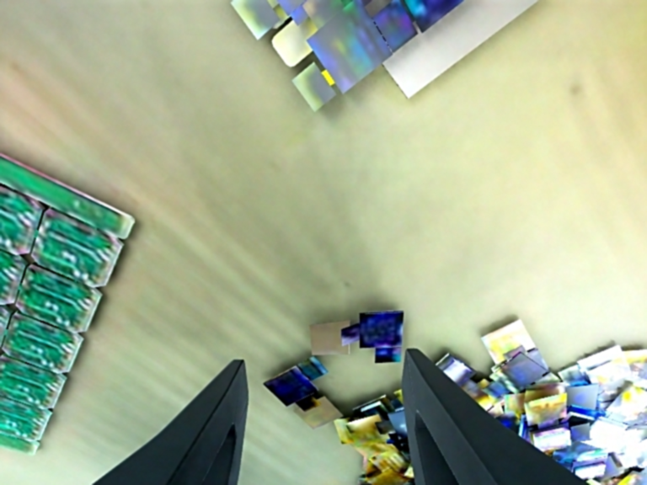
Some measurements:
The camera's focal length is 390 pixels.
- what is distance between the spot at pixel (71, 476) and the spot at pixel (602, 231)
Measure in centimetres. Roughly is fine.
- 19 cm
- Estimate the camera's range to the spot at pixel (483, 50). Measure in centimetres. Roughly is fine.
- 8 cm
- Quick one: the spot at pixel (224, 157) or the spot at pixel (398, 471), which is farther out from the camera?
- the spot at pixel (398, 471)
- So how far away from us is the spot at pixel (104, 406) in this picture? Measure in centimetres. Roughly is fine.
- 12 cm
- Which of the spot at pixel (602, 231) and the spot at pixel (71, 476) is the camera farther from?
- the spot at pixel (71, 476)
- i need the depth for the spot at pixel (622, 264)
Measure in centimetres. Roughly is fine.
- 10 cm
